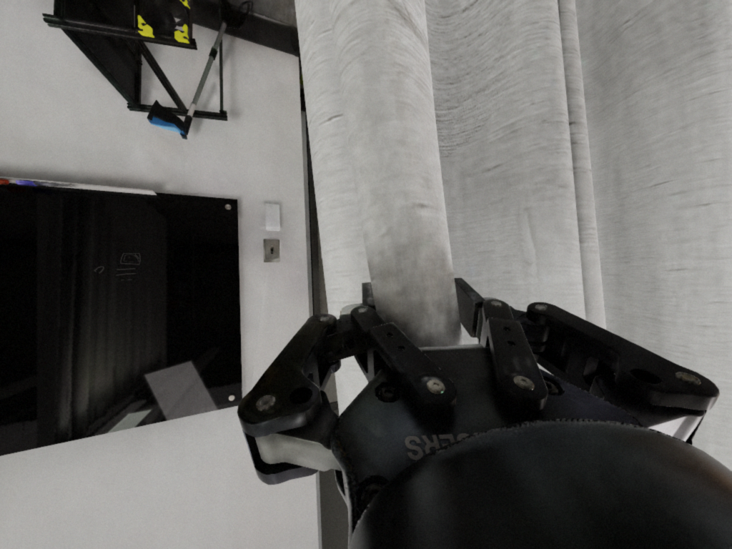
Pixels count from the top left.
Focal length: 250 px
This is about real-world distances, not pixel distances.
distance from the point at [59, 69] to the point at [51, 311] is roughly 36 in
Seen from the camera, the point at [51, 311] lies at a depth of 34 in.
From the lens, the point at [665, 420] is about 3 in away.
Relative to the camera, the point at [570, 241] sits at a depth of 8 in.
